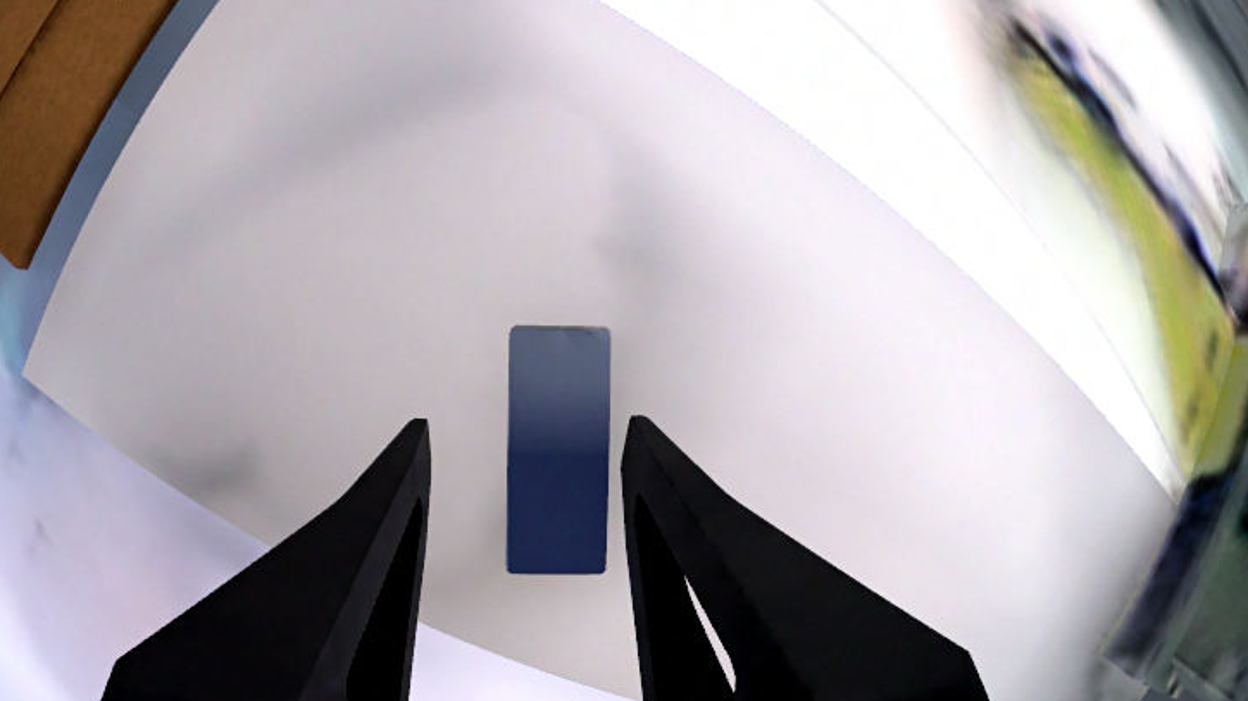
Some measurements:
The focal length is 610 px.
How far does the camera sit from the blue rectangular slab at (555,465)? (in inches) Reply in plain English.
The estimated depth of the blue rectangular slab at (555,465) from the camera is 5.2 inches.
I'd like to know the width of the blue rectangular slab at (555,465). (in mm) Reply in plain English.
The breadth of the blue rectangular slab at (555,465) is about 23 millimeters.
